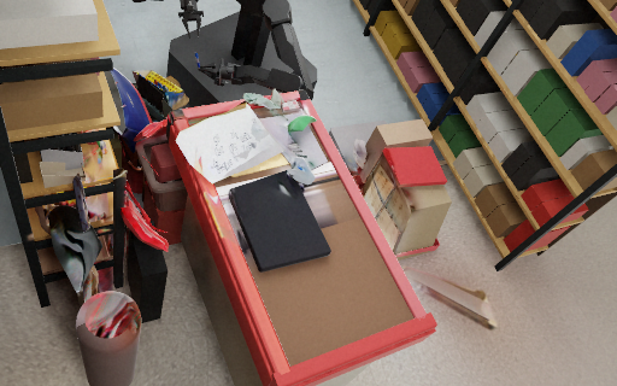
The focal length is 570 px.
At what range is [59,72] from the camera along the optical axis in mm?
1324

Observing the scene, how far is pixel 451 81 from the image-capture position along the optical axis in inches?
121.83

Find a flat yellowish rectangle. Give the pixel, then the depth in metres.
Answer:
(272,163), 1.969 metres

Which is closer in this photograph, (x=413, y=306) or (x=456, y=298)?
(x=413, y=306)

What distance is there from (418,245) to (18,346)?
1801 mm

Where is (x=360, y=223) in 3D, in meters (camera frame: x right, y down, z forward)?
(0.177, 0.104, 1.935)

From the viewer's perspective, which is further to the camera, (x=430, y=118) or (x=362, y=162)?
(x=430, y=118)

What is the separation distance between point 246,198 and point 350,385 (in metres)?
1.068

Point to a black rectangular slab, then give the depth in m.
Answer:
[269,209], 1.832 m

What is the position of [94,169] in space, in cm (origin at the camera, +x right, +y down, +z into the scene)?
(-66.9, -7.3, 178.8)

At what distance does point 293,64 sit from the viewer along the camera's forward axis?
7.635ft

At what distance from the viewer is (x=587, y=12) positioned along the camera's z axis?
2.455 metres

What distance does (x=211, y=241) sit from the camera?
5.987 feet

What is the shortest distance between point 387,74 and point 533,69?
1.139 metres

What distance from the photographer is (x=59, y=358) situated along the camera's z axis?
218.6 cm

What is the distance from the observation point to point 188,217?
2.240 m

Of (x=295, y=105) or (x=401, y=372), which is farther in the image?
(x=401, y=372)

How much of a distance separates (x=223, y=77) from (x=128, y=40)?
985mm

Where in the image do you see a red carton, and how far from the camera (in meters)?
(405, 168), 2.655 meters

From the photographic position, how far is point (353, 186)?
2.000 meters
